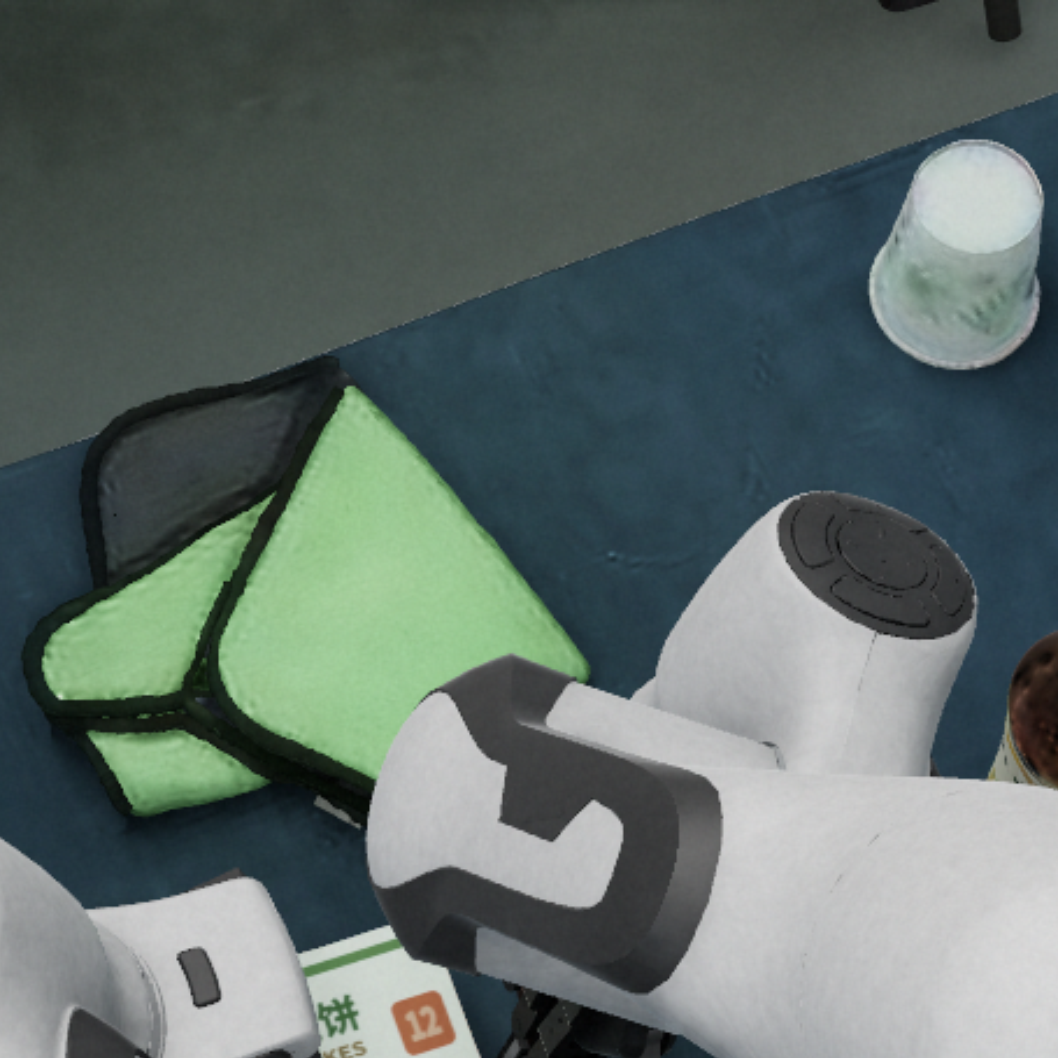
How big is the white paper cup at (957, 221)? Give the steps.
True span: about 10.3 cm
Edge pixels: (951, 369), (961, 139)
Span in the image = sqrt((961 - 951)^2 + (369 - 139)^2) = 230 px
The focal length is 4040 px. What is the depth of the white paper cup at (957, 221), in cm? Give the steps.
Depth = focal length * true span / span in the image = 4040 * 10.3 / 230 = 180.9 cm
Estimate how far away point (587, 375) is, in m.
1.723
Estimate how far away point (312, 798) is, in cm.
163.4
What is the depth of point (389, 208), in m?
2.609
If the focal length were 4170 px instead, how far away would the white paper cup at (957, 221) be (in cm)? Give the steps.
Depth = focal length * true span / span in the image = 4170 * 10.3 / 230 = 186.7 cm
